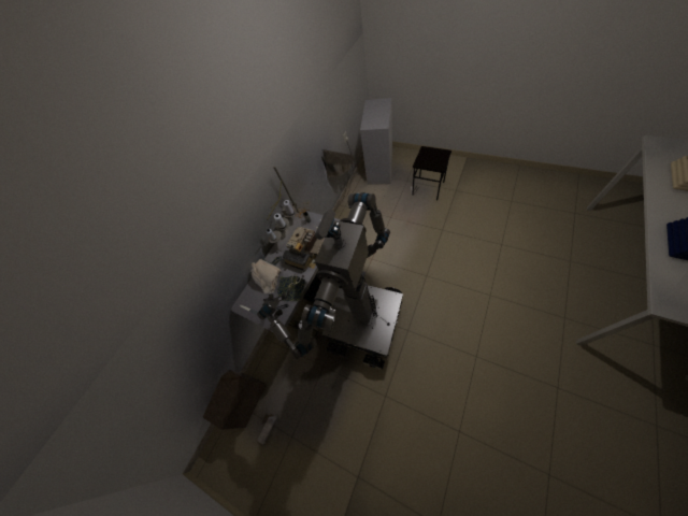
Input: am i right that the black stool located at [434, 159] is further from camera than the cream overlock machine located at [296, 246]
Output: yes
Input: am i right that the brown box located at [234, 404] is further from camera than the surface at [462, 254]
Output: no
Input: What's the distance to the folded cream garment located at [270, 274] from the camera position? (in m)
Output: around 2.17 meters
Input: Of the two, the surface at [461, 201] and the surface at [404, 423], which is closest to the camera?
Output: the surface at [404, 423]
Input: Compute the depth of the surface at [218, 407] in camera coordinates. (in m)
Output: around 2.15 meters
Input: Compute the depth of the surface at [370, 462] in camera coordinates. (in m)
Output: around 2.13 meters
